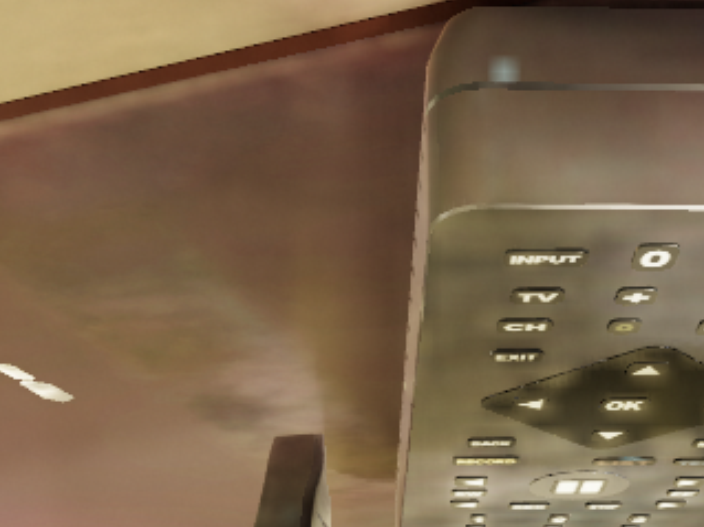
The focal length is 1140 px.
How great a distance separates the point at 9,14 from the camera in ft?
0.402

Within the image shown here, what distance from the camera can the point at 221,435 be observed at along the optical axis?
242 mm

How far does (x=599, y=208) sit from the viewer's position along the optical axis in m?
0.101

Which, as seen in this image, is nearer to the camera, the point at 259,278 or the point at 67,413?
the point at 259,278

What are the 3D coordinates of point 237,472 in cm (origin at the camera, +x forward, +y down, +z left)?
(26.6, 4.9, 2.7)

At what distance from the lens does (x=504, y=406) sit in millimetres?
145

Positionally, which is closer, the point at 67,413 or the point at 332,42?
the point at 332,42

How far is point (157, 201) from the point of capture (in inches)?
6.06

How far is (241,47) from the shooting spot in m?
0.124

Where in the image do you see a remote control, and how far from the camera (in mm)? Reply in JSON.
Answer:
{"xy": [566, 201], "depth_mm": 101}

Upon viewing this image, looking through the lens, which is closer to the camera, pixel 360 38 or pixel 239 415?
pixel 360 38

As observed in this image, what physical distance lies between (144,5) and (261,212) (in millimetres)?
42

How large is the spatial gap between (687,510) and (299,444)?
7.6cm

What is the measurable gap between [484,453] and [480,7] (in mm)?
73

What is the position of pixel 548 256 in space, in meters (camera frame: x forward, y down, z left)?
(0.108, -0.001, -0.019)

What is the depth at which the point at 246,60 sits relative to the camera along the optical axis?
0.413 ft

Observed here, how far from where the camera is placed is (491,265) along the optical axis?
111mm

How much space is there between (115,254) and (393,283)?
0.137 ft
